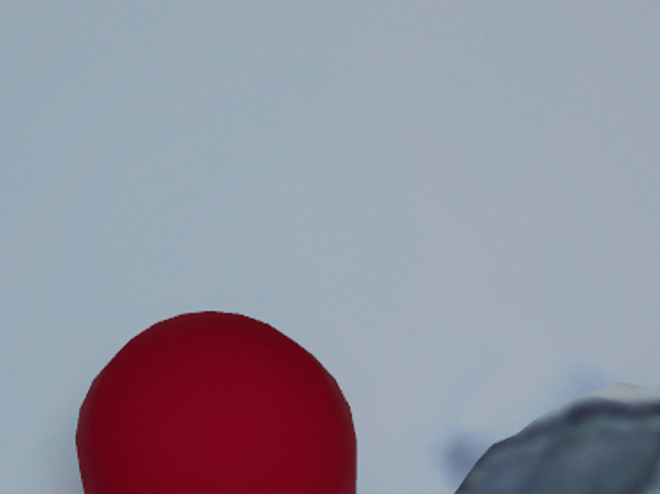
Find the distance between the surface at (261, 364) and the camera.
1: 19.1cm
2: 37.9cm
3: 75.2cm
2

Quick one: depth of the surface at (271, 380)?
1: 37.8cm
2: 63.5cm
1

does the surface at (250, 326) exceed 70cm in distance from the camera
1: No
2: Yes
1

